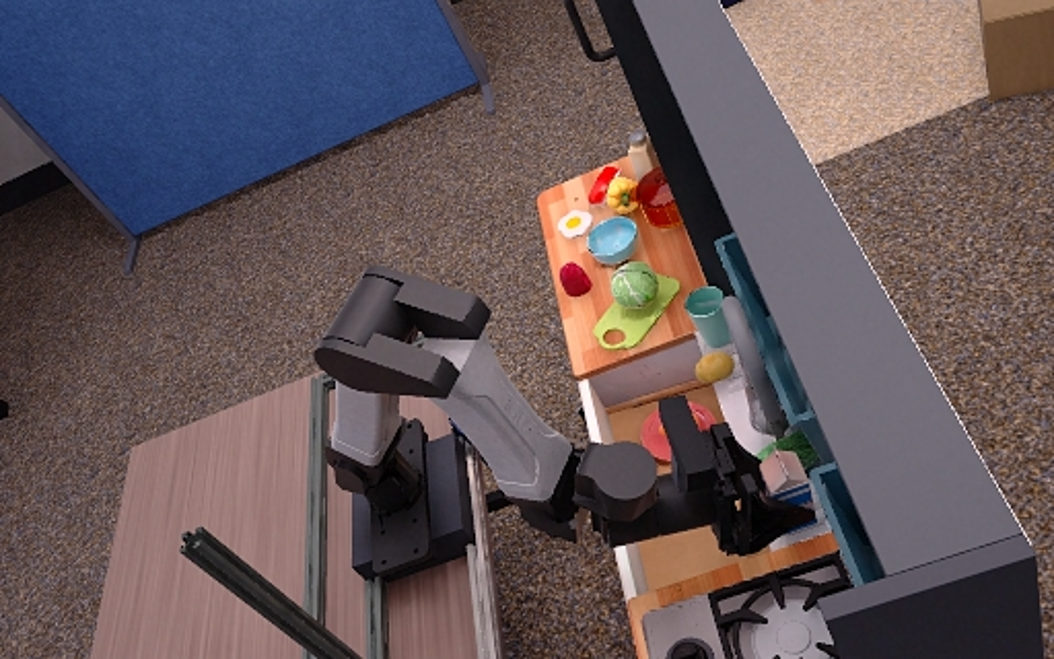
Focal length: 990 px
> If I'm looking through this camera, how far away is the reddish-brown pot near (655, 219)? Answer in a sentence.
The depth of the reddish-brown pot near (655, 219) is 1.4 m.
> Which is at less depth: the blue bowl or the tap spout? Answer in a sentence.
The nearer to the camera, of the blue bowl and the tap spout, is the tap spout.
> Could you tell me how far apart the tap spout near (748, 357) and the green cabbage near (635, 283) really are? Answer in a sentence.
The Euclidean distance from the tap spout near (748, 357) to the green cabbage near (635, 283) measures 0.3 m.
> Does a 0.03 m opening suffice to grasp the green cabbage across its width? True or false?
False
